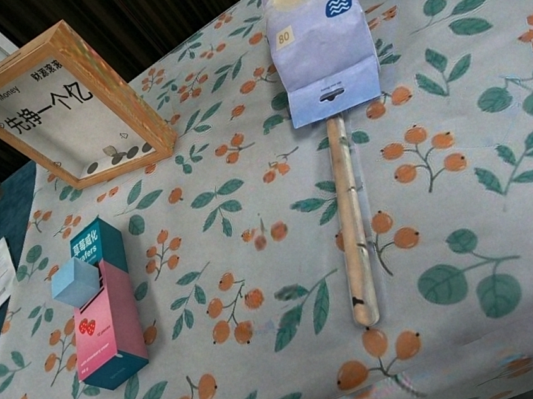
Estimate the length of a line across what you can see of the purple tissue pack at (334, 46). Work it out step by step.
Physical size ~ 10.5 cm
Edges: (275, 65), (370, 35)
Size in pixels = sqrt((370 - 275)**2 + (65 - 35)**2) = 100 px
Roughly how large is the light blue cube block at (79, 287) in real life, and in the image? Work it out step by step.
Physical size ~ 4.8 cm
Edges: (61, 267), (90, 299)
Size in pixels = sqrt((90 - 61)**2 + (299 - 267)**2) = 43 px
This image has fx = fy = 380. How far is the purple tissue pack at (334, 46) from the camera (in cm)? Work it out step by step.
Depth = focal length * physical size / size in pixels = 380 * 10.5 / 100 = 39.9 cm
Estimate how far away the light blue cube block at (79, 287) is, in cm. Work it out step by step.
Depth = focal length * physical size / size in pixels = 380 * 4.8 / 43 = 42.4 cm
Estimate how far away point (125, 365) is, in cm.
38.8
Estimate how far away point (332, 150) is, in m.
0.402
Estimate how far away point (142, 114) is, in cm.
54.9
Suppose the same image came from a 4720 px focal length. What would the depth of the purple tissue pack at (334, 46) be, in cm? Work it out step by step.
Depth = focal length * physical size / size in pixels = 4720 * 10.5 / 100 = 495.6 cm
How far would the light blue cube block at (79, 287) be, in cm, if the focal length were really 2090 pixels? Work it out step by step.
Depth = focal length * physical size / size in pixels = 2090 * 4.8 / 43 = 233.3 cm
